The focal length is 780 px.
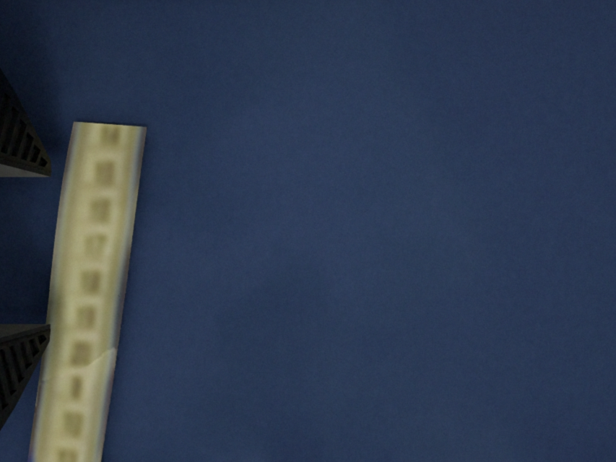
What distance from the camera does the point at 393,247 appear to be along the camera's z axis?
214 mm

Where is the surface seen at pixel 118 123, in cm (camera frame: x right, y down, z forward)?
(-5.3, -3.0, 21.9)

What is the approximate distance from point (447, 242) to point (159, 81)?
9.2cm

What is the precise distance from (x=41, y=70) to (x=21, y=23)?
15 mm

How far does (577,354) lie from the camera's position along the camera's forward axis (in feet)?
0.689

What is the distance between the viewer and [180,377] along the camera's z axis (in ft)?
0.710

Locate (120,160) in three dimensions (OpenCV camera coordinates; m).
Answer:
(-0.052, -0.019, 0.216)

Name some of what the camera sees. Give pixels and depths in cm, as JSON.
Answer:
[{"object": "yellow measuring tape", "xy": [94, 266], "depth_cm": 21.6}]

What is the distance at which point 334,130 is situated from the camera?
0.216 m

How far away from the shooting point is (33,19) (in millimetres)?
222

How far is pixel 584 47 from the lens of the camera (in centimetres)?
21.2

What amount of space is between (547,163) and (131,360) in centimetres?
12.7

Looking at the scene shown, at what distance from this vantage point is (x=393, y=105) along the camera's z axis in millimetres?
215

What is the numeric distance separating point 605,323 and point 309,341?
0.081 meters

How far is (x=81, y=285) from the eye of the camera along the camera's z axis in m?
0.216
